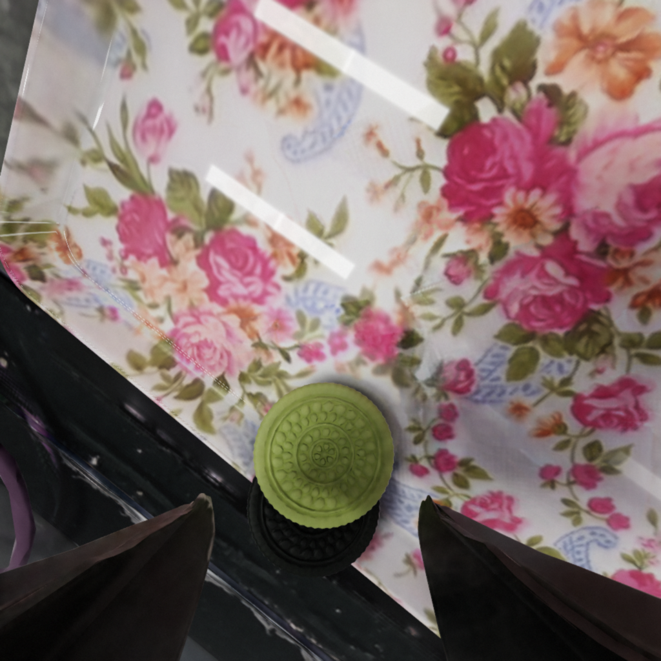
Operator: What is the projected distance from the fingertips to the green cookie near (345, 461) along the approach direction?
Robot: about 2.4 centimetres
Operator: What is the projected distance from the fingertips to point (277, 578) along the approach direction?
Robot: about 3.7 centimetres
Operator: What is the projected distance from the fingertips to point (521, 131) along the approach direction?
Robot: about 4.9 centimetres
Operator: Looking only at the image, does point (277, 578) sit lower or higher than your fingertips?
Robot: lower
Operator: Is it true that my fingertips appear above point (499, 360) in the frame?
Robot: no
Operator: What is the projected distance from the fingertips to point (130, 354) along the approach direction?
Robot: about 6.1 centimetres
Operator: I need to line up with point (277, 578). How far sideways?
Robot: left by 2.2 centimetres
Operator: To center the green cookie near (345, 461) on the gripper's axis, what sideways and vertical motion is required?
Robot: right by 0.8 centimetres and down by 2.0 centimetres
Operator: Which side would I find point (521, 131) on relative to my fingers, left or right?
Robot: right
